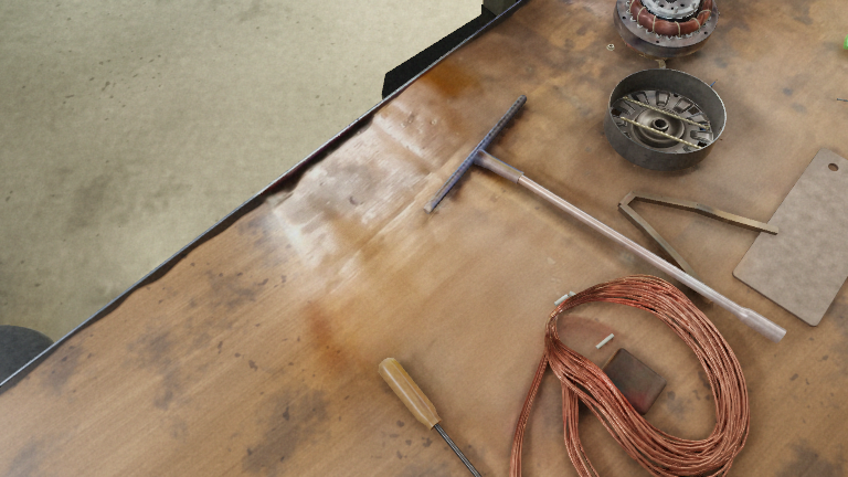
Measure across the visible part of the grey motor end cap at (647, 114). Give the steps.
Actual size ~ 14.4 cm
Edges: (608, 103), (719, 136)
Size in pixels = sqrt((719 - 608)**2 + (136 - 103)**2) = 116 px
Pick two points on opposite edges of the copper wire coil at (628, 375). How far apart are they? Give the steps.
Actual size ~ 21.1 cm
Edges: (534, 375), (743, 375)
Size in pixels = 743 - 534 = 209 px
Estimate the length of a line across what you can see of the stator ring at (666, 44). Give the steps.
Actual size ~ 11.9 cm
Edges: (619, 34), (712, 34)
Size in pixels = 712 - 619 = 93 px
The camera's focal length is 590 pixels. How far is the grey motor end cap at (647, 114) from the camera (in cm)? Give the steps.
Distance = focal length * actual size / size in pixels = 590 * 14.4 / 116 = 73.2 cm
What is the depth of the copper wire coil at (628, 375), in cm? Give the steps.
Distance = focal length * actual size / size in pixels = 590 * 21.1 / 209 = 59.6 cm
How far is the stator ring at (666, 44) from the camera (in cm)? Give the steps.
Distance = focal length * actual size / size in pixels = 590 * 11.9 / 93 = 75.5 cm
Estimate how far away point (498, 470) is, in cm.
59.4
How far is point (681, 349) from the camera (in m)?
0.643
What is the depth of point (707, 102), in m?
0.766
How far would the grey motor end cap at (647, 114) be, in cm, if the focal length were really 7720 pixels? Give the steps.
Distance = focal length * actual size / size in pixels = 7720 * 14.4 / 116 = 958.3 cm
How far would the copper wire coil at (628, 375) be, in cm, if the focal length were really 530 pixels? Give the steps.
Distance = focal length * actual size / size in pixels = 530 * 21.1 / 209 = 53.5 cm
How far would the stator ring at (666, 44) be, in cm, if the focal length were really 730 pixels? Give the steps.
Distance = focal length * actual size / size in pixels = 730 * 11.9 / 93 = 93.4 cm
